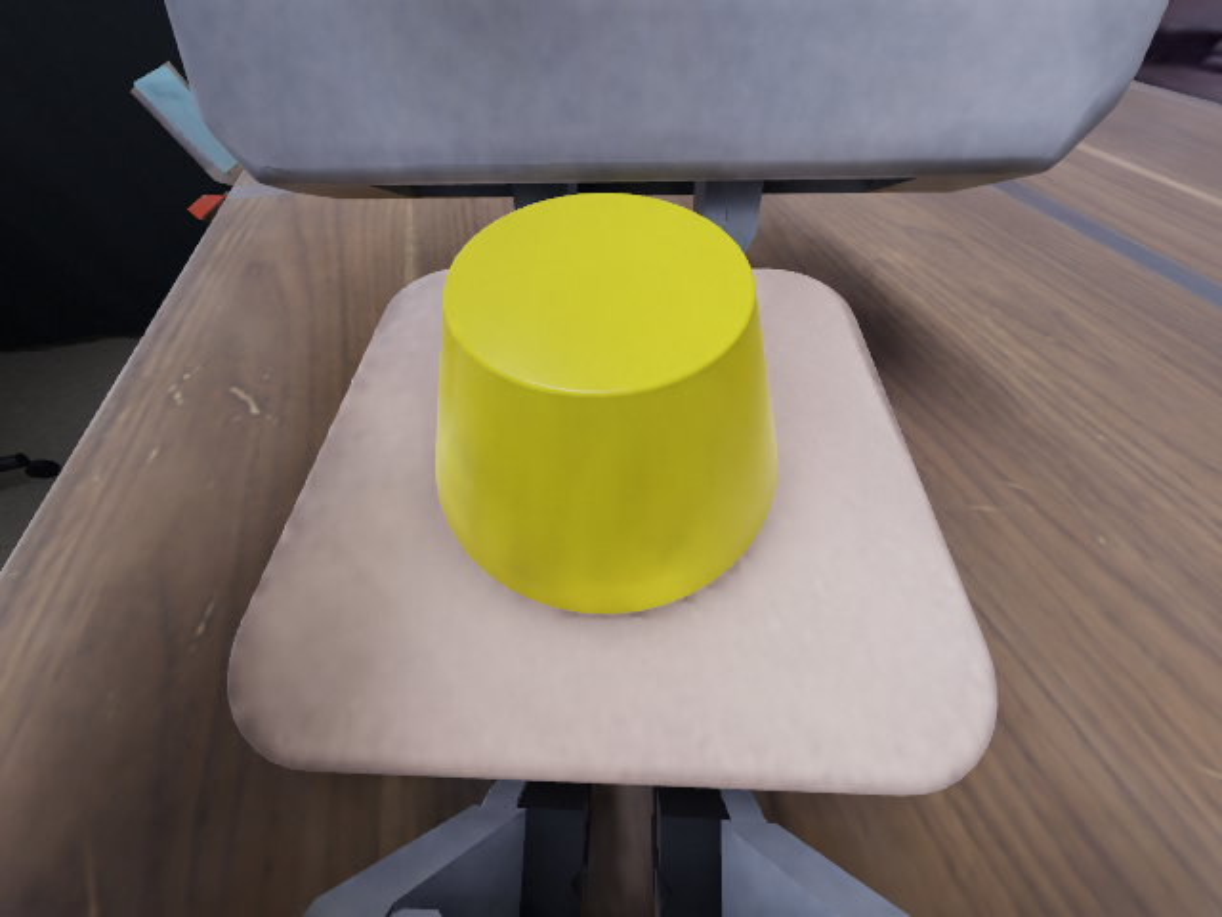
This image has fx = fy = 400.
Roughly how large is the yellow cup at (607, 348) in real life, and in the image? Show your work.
Actual size ≈ 4.9 cm
Edge pixels: (607, 193), (607, 613)
Size in pixels = 613 - 193 = 420 px
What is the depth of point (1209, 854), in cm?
7.9
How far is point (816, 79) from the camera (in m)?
0.08
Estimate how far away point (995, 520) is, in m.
0.12
